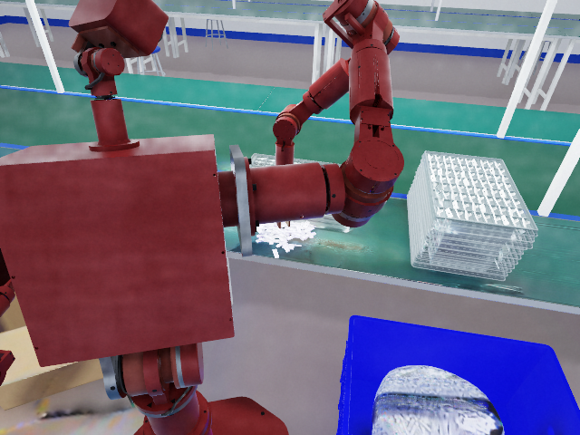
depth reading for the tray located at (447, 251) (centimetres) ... 102.1
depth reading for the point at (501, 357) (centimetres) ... 141.1
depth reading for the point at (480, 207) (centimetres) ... 101.0
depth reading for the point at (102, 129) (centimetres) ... 52.5
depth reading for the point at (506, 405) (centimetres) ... 156.4
